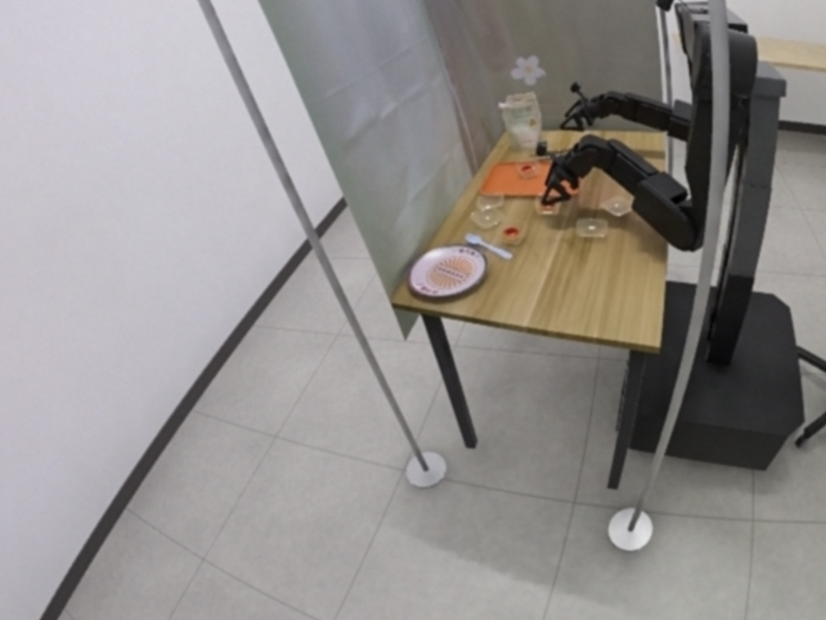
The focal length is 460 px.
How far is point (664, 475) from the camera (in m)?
1.210
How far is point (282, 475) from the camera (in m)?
1.699
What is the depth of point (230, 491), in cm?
170.6
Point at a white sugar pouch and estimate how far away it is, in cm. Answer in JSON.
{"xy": [525, 119], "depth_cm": 138.5}
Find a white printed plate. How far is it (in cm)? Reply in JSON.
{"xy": [443, 266], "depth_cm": 109.9}
